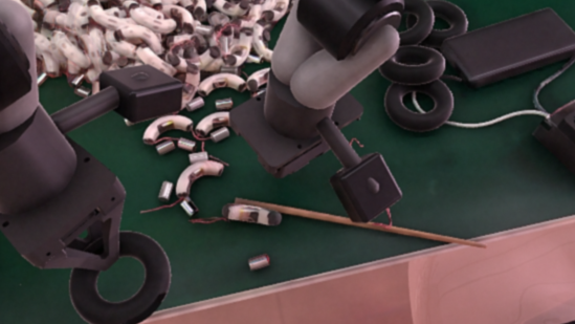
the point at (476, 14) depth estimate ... 63.6 cm
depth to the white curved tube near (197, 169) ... 48.9 cm
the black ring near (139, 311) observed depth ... 32.2 cm
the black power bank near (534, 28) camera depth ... 59.4 cm
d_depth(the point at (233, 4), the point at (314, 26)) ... 28.8 cm
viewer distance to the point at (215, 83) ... 55.1 cm
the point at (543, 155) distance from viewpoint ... 52.8 cm
